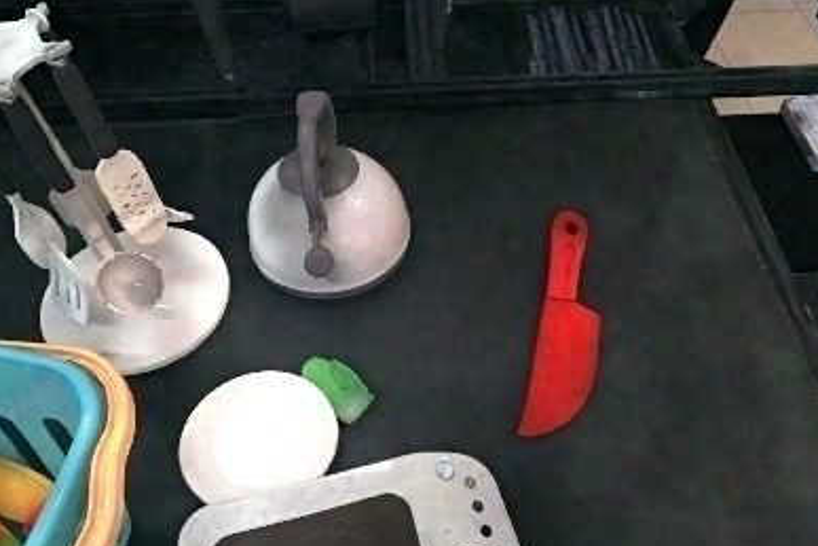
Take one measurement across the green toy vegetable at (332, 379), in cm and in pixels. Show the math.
True size ≈ 5.2 cm
Endpoints: (313, 357), (361, 412)
Size in the image = √((361 − 313)² + (412 − 357)²) = 73 px
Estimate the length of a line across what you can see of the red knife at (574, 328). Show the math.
True size ≈ 4.1 cm
Endpoints: (541, 323), (597, 332)
Size in the image = √((597 − 541)² + (332 − 323)²) = 57 px
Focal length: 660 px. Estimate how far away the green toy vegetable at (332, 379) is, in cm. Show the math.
Depth = focal length × true size ÷ size in the image = 660 × 5.2 ÷ 73 = 47.0 cm
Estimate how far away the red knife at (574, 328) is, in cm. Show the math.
Depth = focal length × true size ÷ size in the image = 660 × 4.1 ÷ 57 = 47.5 cm
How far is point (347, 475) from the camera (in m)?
0.379
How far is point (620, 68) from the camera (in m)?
0.649
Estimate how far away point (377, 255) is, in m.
0.476
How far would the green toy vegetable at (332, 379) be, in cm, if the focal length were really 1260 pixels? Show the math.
Depth = focal length × true size ÷ size in the image = 1260 × 5.2 ÷ 73 = 89.8 cm
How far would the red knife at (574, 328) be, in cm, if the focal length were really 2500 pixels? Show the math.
Depth = focal length × true size ÷ size in the image = 2500 × 4.1 ÷ 57 = 179.8 cm
